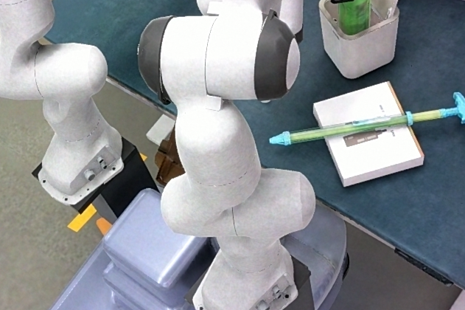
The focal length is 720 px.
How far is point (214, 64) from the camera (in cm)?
92.8
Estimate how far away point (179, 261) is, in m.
1.562
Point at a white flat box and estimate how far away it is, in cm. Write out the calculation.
Location: (386, 154)
Opposite edges: (334, 162), (416, 139)
Apparent size = sqrt((416 - 334)^2 + (162 - 139)^2) = 85 px
Real size: about 17.4 cm
Distance from the camera = focal length * real size / apparent size = 720 * 17.4 / 85 = 147.4 cm
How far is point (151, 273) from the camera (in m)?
1.565
